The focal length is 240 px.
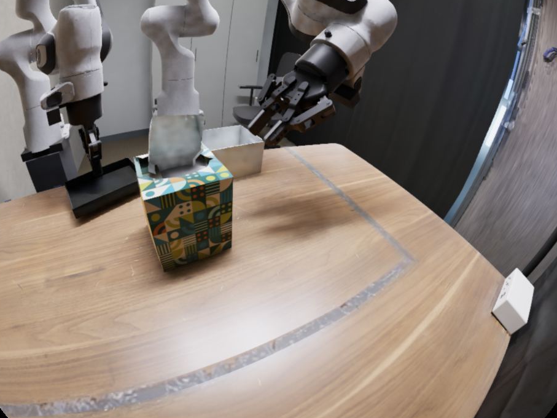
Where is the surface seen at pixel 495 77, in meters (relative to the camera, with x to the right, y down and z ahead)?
(1.332, -0.780, 0.861)

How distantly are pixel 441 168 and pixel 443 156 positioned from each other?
8.8 cm

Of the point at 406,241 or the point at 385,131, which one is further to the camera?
the point at 385,131

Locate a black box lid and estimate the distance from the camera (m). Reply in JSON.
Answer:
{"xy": [116, 177], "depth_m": 0.424}

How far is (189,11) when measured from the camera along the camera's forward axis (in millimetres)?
493

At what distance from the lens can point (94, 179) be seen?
404 millimetres

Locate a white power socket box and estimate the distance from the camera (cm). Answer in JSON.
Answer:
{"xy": [521, 289], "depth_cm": 27.8}

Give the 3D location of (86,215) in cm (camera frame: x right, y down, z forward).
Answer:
(-36.2, 1.6, 34.7)

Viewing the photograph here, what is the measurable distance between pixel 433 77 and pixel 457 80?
0.635ft

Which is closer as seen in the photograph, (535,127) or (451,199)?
(535,127)

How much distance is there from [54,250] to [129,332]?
216 millimetres

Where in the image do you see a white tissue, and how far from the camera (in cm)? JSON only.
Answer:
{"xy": [166, 139], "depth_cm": 25.9}

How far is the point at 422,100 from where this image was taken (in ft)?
4.55

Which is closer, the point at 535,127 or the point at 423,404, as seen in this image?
the point at 423,404

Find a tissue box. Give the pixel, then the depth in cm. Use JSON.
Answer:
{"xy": [197, 200], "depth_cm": 26.8}

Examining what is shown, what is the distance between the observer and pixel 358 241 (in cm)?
41.2

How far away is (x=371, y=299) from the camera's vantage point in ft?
1.04

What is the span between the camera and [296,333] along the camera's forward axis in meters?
0.27

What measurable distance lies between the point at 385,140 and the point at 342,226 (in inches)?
64.58

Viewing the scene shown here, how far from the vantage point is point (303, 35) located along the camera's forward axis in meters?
0.38

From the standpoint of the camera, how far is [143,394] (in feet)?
0.56
